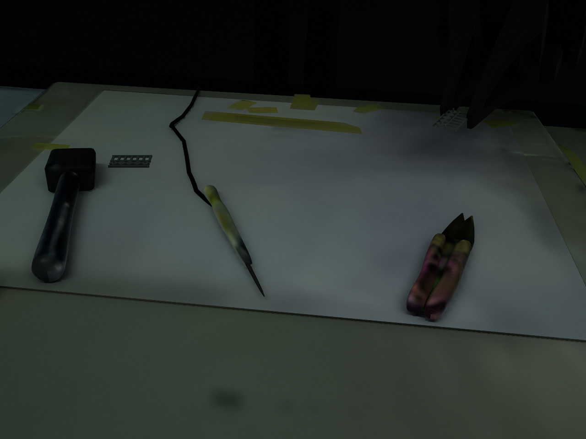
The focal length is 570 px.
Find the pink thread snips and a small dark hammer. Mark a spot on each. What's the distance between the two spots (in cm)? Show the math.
Pink thread snips: pixel (421, 297), depth ≈ 27.7 cm
Small dark hammer: pixel (50, 257), depth ≈ 28.5 cm
Difference across the image ≈ 18.6 cm
Depth difference = 28.5 − 27.7 = 0.8 cm
Total distance = √(difference across the image² + depth difference²) = √(18.6² + 0.8²) = 18.6 cm
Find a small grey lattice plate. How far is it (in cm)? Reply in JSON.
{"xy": [457, 120], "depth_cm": 36.1}
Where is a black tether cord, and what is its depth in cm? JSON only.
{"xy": [179, 135], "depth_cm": 43.6}
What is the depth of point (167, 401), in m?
0.235
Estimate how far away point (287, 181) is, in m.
0.388
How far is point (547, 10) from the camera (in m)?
0.362
